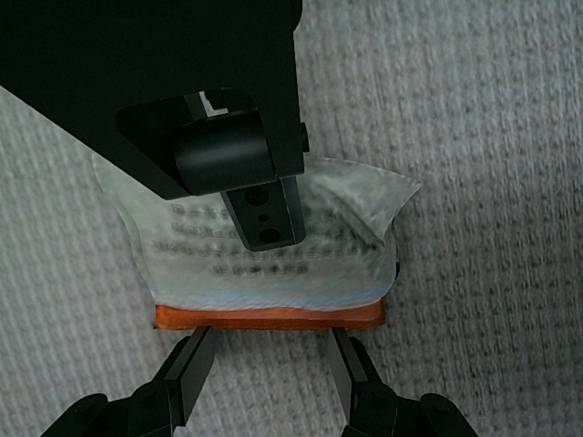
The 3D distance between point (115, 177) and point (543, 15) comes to 20.3 centimetres.
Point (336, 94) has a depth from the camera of 13.1 centimetres.
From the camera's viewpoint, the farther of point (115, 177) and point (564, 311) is point (564, 311).
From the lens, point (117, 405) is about 9.5 centimetres away.
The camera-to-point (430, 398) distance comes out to 9.2 centimetres.
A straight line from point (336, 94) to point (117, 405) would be 15.8 centimetres long.
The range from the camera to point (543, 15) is 12.5 centimetres.
